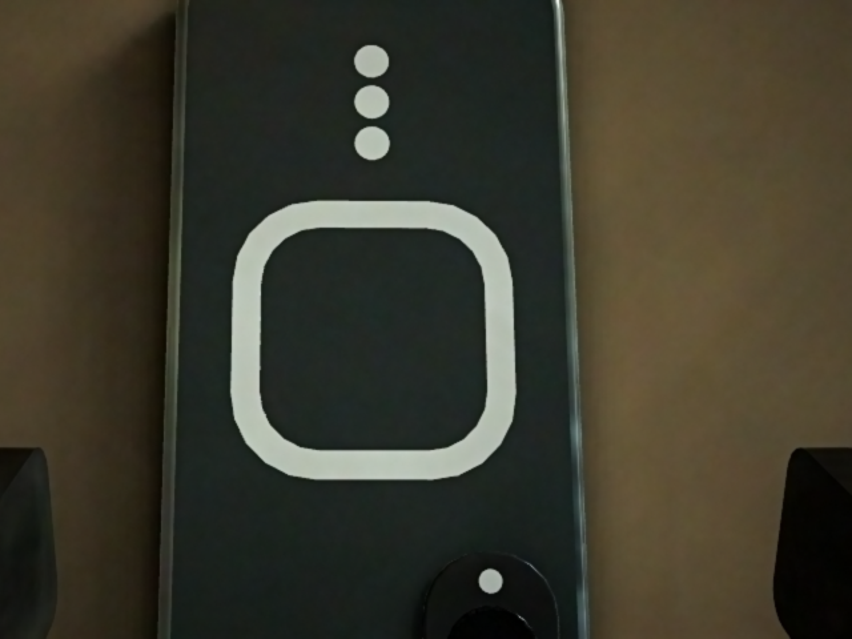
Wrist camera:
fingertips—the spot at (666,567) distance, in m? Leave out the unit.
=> 0.083
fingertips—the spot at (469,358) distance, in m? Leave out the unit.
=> 0.059
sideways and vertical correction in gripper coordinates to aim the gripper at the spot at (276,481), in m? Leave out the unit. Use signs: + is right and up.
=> -0.019, -0.022
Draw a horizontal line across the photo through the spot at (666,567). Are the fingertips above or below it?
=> above
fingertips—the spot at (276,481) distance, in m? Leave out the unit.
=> 0.055
